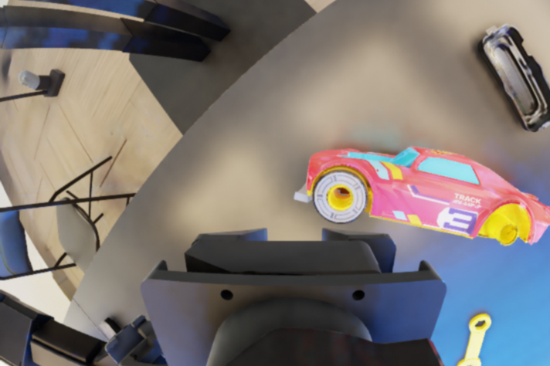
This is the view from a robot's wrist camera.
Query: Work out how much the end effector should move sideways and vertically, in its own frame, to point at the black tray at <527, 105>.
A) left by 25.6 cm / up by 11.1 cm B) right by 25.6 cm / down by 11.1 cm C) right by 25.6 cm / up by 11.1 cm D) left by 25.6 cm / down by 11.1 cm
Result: C
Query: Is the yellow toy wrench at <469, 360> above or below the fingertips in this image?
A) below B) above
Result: A
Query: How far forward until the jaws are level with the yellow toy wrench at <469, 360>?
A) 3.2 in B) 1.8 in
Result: A
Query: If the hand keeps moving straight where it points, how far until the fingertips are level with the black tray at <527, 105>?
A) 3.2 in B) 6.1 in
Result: A
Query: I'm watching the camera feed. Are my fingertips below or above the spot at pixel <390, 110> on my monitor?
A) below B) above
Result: A
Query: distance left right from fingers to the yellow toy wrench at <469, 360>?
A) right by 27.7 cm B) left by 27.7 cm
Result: A
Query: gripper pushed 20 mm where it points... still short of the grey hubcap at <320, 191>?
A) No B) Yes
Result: B
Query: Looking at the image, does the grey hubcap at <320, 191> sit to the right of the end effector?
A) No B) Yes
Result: B
